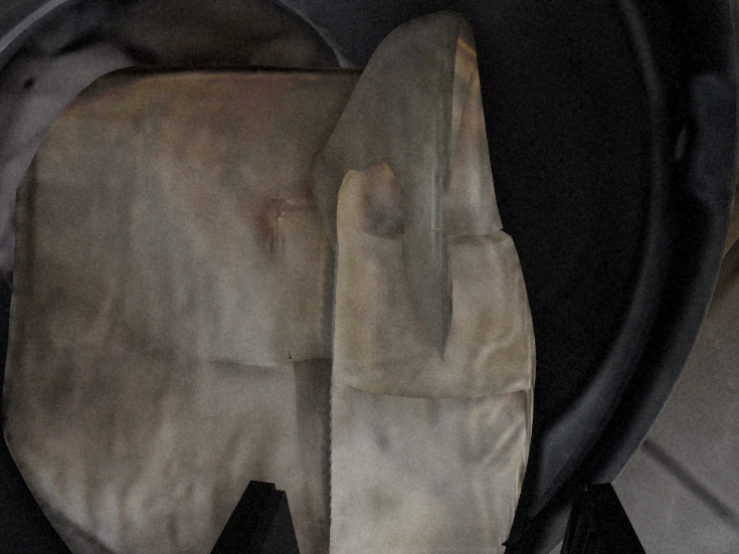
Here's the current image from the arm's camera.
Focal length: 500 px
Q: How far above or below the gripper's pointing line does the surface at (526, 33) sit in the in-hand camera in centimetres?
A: up 12.0
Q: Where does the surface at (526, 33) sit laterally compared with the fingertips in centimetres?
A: right 2.3
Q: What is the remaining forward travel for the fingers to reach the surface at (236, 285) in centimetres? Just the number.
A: 5.0
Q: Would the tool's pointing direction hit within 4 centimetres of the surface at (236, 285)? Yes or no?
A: no
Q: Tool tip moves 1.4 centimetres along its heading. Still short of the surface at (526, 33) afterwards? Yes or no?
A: yes
